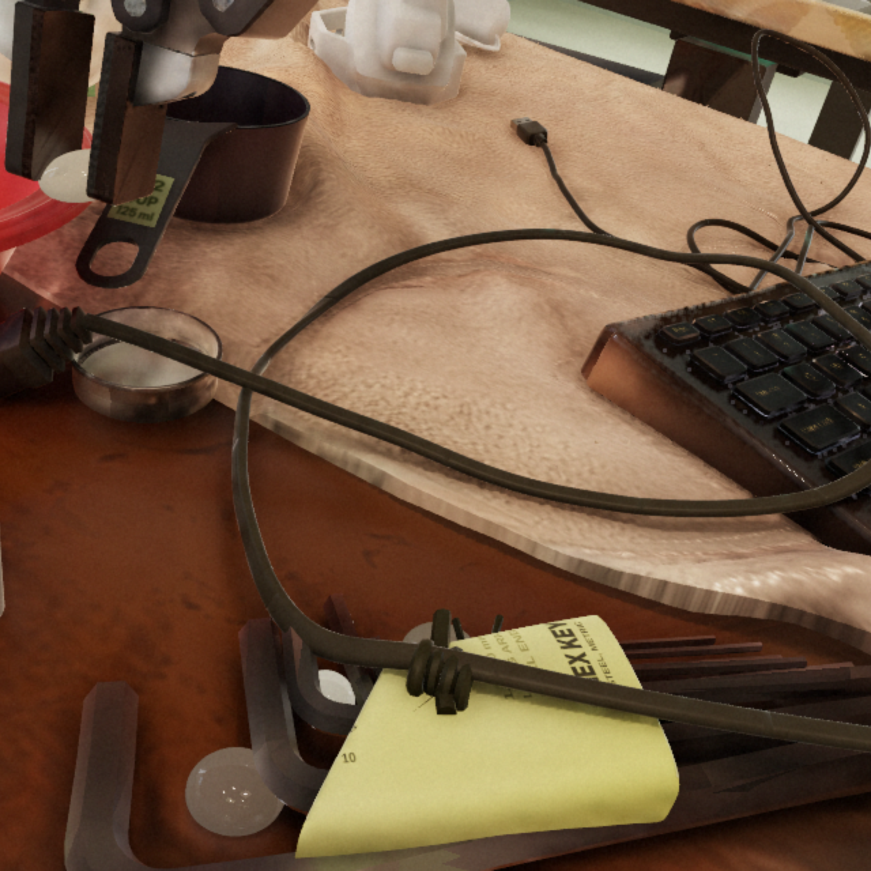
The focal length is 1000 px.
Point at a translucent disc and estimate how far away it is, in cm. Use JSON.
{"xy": [215, 802], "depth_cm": 18.9}
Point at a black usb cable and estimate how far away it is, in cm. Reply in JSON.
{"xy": [730, 225], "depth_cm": 49.7}
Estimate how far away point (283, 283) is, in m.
0.365
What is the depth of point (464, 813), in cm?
18.3
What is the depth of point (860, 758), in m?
0.219
